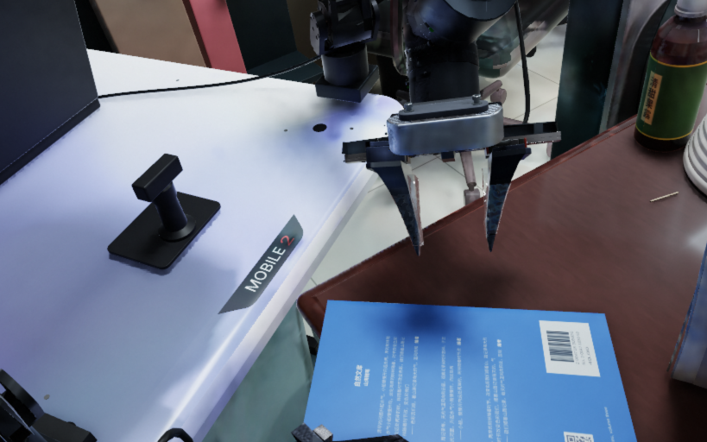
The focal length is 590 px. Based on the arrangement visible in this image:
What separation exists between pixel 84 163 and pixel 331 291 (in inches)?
17.03

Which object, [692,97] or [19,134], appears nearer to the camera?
[692,97]

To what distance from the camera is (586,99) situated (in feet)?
2.59

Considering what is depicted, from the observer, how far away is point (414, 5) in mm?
444

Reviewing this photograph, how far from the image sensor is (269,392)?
0.94 metres

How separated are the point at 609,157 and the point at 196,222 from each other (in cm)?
46.5

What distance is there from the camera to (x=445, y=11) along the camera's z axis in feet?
1.31

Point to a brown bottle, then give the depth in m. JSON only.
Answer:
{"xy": [676, 77], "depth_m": 0.584}

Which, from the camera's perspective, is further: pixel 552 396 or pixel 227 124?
pixel 227 124

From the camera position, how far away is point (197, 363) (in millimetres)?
538

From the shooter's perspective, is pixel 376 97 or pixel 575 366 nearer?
pixel 575 366

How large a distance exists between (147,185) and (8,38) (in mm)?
290

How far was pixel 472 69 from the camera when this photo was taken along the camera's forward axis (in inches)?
18.11

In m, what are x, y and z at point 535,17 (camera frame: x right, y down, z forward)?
(0.461, -0.515, 1.506)

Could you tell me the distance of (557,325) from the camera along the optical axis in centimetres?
47.7

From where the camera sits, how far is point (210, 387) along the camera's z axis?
1.730 ft

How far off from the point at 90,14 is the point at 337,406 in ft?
4.51

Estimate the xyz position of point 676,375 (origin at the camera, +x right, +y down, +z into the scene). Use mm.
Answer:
(242, 116, 441)
